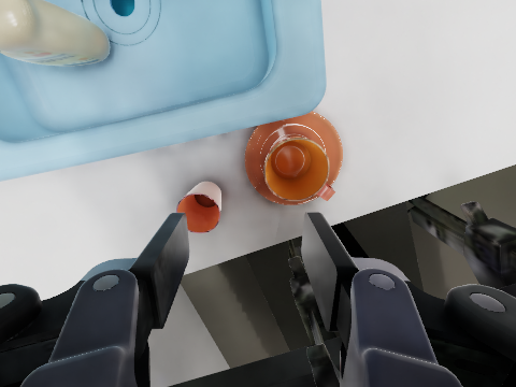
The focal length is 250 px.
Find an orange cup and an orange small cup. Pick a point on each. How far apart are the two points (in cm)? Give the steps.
Orange cup: at (297, 173), depth ~ 26.3 cm
Orange small cup: at (206, 216), depth ~ 26.3 cm
Offset in the image plane ~ 10.4 cm
Depth offset = 26.3 - 26.3 = 0.0 cm
Straight-line distance = sqrt(offset in the image plane**2 + depth offset**2) = sqrt(10.4**2 + 0.0**2) = 10.4 cm
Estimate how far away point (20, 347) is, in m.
0.048
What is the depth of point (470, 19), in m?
0.221
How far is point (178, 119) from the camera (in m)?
0.157
